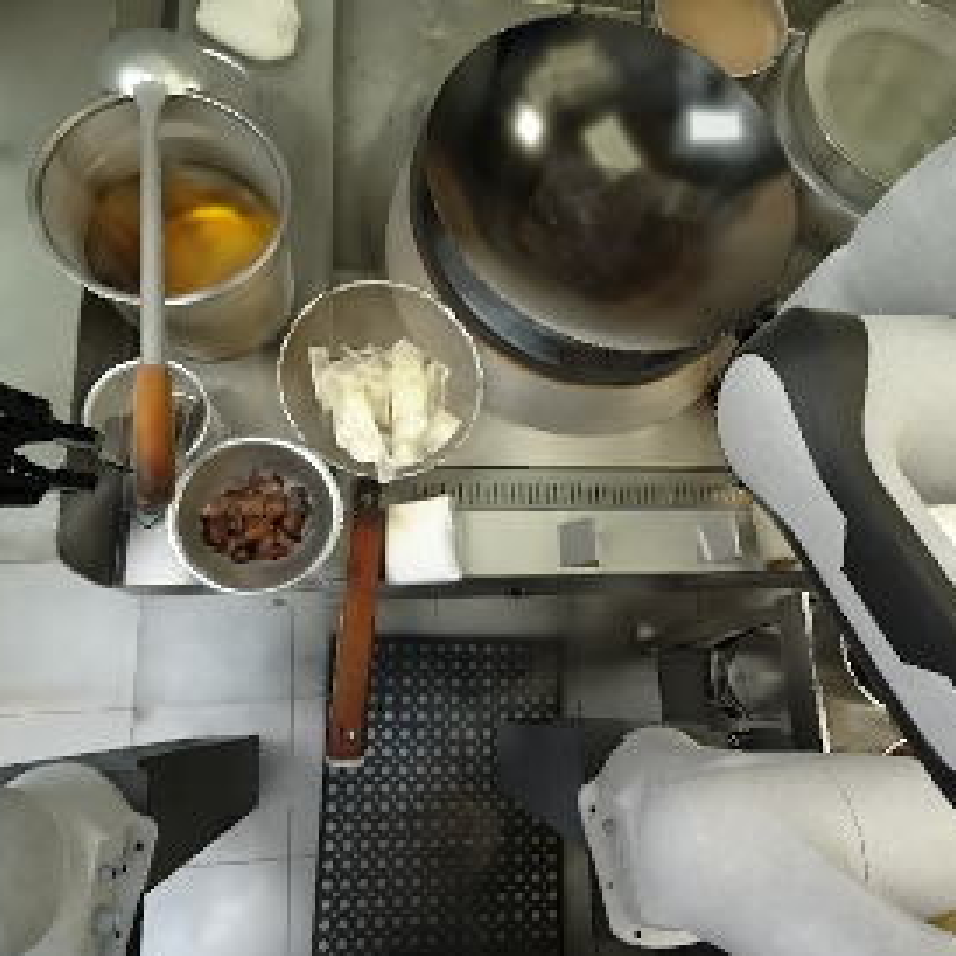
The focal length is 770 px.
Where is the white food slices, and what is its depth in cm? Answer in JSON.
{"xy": [393, 418], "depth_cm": 93.4}
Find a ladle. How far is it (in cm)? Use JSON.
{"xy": [159, 50], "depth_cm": 77.0}
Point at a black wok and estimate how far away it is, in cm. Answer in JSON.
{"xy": [569, 162], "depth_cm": 99.8}
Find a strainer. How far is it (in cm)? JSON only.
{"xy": [446, 341], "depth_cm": 98.2}
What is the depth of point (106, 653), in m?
1.550
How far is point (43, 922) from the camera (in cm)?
44.6
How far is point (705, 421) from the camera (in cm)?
108.9
